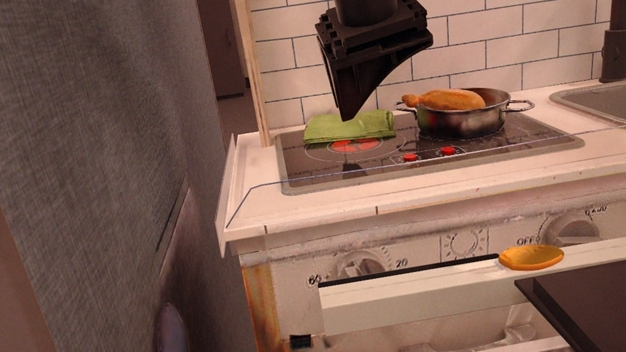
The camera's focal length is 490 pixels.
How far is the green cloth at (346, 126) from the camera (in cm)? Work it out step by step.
Physical size: about 10.4 cm
Edges: (304, 130), (392, 122)
Size in the image = sqrt((392 - 304)^2 + (130 - 122)^2) = 88 px
Distance from the camera = focal length * physical size / size in the image = 490 * 10.4 / 88 = 57.9 cm
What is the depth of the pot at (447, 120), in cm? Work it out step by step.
Physical size: about 11.9 cm
Edges: (414, 117), (534, 106)
Size in the image = sqrt((534 - 414)^2 + (117 - 106)^2) = 121 px
Distance from the camera = focal length * physical size / size in the image = 490 * 11.9 / 121 = 48.2 cm
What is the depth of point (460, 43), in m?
0.635
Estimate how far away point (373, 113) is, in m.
0.607
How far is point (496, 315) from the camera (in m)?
0.447
